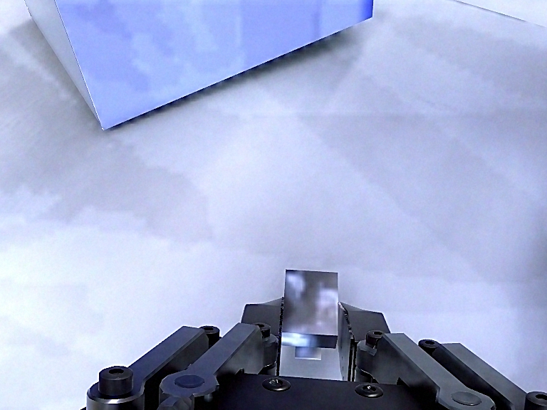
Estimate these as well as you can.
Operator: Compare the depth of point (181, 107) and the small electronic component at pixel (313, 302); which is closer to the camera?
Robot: Closer: the small electronic component at pixel (313, 302)
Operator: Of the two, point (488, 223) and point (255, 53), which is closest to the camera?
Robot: Point (488, 223) is in front.
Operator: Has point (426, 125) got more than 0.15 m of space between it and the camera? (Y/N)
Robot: Y.
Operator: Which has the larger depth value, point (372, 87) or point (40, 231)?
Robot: The more distant is point (372, 87).
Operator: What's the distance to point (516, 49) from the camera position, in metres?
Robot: Close to 0.397 m.
